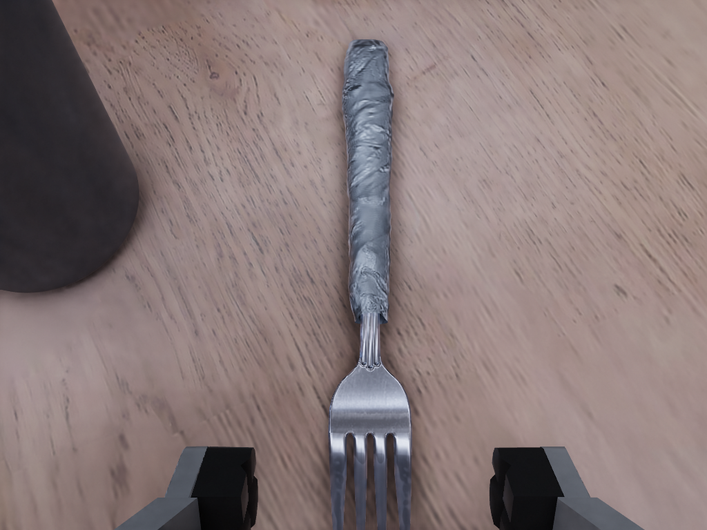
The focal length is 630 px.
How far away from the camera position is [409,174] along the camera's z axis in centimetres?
23.6

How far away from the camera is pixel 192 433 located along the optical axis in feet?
0.657

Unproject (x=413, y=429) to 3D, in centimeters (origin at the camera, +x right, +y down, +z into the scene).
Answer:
(1.9, 5.2, 20.0)

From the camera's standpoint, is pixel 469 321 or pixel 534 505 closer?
pixel 534 505

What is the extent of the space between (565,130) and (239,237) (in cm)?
13.1

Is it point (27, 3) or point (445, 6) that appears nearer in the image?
point (27, 3)

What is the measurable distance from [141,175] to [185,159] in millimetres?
17

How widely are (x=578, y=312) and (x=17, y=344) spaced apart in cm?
19.0

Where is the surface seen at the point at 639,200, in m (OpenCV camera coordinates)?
(0.105, -0.024, 0.231)

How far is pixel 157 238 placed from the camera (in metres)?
0.226

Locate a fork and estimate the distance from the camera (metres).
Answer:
(371, 408), 0.200 metres

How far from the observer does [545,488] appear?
0.121 metres

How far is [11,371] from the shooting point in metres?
0.208

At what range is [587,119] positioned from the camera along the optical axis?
0.804ft

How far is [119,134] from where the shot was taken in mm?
243

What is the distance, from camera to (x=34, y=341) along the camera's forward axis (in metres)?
0.212

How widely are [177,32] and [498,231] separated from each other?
0.509ft

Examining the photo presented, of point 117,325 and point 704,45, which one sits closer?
point 117,325
